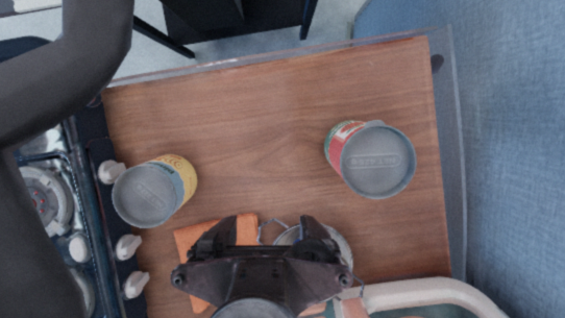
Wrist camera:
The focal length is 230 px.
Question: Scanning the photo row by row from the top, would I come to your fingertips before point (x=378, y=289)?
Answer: yes

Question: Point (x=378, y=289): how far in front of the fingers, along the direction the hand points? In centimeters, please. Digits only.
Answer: 8.8

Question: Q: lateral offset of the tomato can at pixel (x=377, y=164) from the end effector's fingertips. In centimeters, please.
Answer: right 9.7

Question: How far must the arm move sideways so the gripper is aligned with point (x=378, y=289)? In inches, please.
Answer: right 5.1

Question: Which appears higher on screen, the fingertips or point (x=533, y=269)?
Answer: the fingertips

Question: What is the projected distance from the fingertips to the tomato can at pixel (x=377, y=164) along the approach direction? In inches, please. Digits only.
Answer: 0.3

